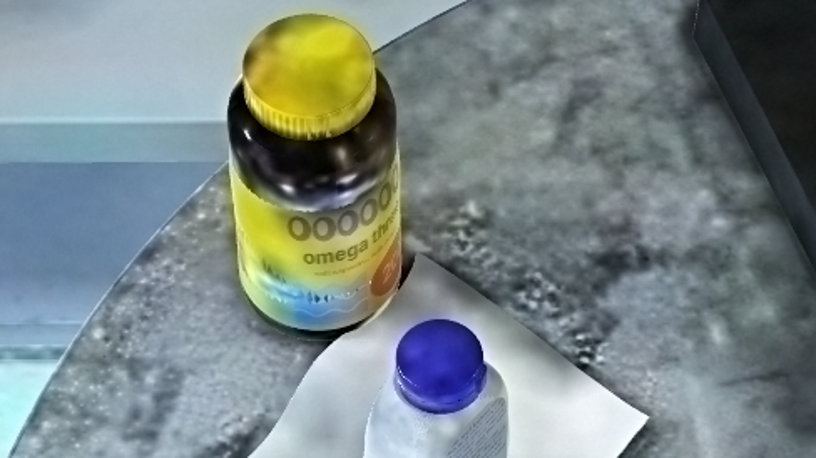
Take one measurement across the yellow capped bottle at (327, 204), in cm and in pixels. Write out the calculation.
Actual size: about 7.6 cm
Opposite edges: (234, 210), (399, 200)
Size in the image = sqrt((399 - 234)^2 + (210 - 200)^2) = 165 px
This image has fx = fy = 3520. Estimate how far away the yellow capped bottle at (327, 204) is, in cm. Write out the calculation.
Depth = focal length * actual size / size in the image = 3520 * 7.6 / 165 = 162.1 cm
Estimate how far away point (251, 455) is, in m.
1.640
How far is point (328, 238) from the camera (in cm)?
161.3
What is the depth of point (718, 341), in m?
1.693
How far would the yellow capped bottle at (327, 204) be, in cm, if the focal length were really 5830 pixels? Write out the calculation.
Depth = focal length * actual size / size in the image = 5830 * 7.6 / 165 = 268.5 cm
